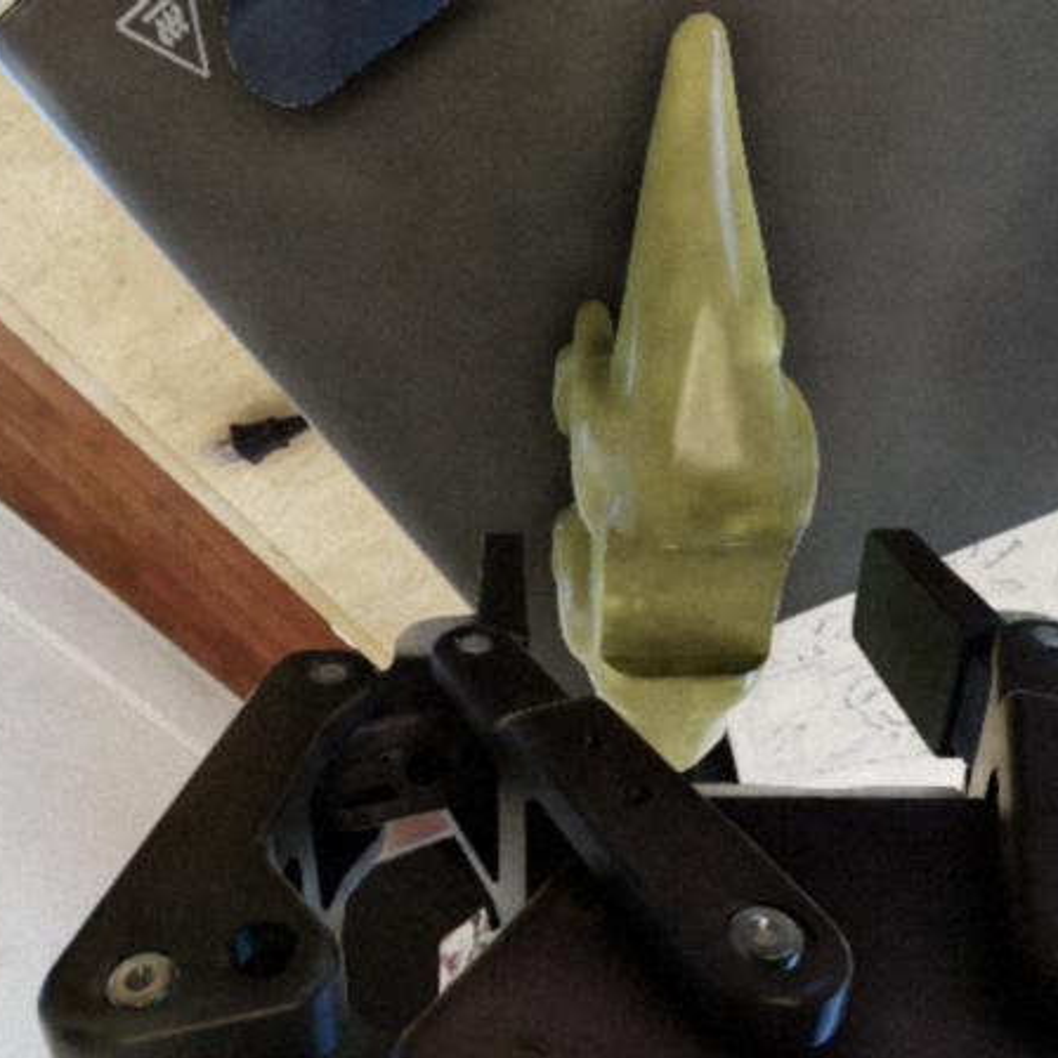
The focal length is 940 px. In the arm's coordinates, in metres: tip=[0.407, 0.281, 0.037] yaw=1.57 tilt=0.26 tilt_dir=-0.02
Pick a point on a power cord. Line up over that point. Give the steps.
Power cord: at (265, 442)
Going straight down, the gripper lands at: (656, 454)
Error right in the picture ~ -0.144 m
Error up in the picture ~ -0.120 m
Picture right, in the arm's axes = (cos(yaw), sin(yaw)) = (cos(1.57), sin(1.57)) = (0.001, 1.000)
Picture up, in the arm's axes = (-sin(yaw), cos(yaw)) = (-1.000, 0.001)
Move = error right * picture right + error up * picture up = -0.144 * (0.001, 1.000) + (-0.120) * (-1.000, 0.001) = (0.120, -0.144) m
Target = tip + move = (0.407, 0.281) + (0.120, -0.144) = (0.527, 0.137) m
Length of the move = sqrt(0.120**2 + (-0.144)**2) = 0.187 m
Lined up to begin with (within 0.02 m)? 0.187 >= 0.02, so no
